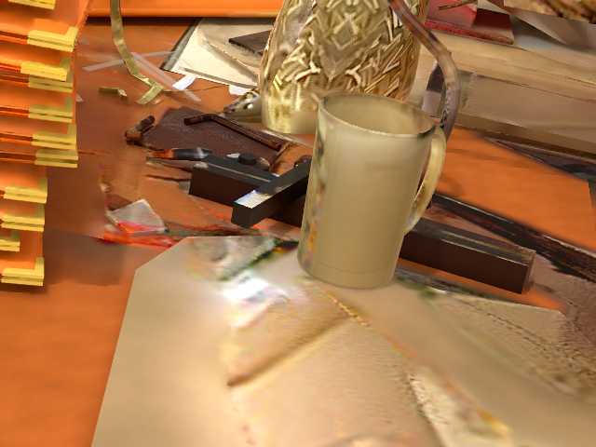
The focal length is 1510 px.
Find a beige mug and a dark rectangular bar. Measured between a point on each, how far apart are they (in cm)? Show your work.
Beige mug: at (365, 196), depth ≈ 87.8 cm
Dark rectangular bar: at (429, 245), depth ≈ 96.1 cm
Offset in the image plane ≈ 5.3 cm
Depth offset = 96.1 - 87.8 = 8.3 cm
Distance = √(offset in the image plane² + depth offset²) = √(5.3² + 8.3²) = 9.8 cm
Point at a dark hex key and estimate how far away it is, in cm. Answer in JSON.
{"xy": [245, 133], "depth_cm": 110.8}
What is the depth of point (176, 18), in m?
1.369
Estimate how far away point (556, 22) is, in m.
1.487
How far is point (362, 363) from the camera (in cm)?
82.2
